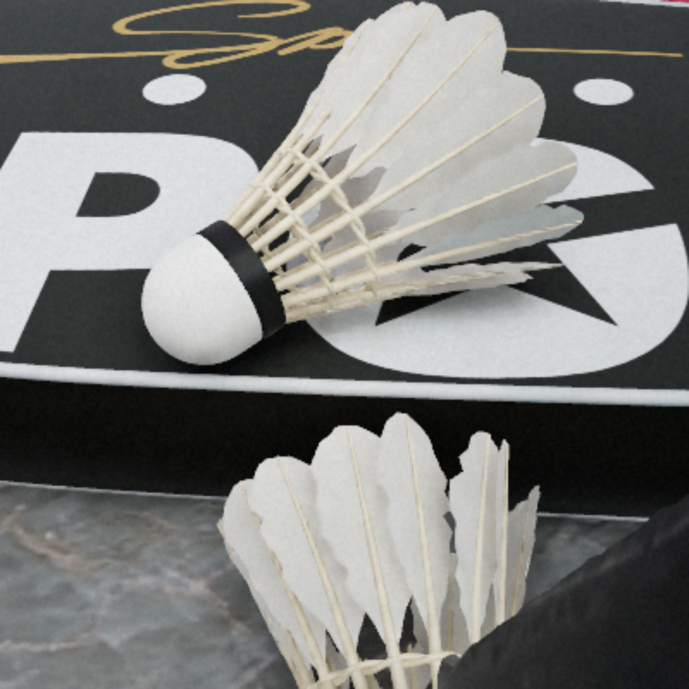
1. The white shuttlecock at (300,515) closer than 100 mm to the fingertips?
yes
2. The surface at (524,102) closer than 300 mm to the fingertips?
yes
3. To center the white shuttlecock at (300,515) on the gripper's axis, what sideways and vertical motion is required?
right: 18 mm and down: 15 mm
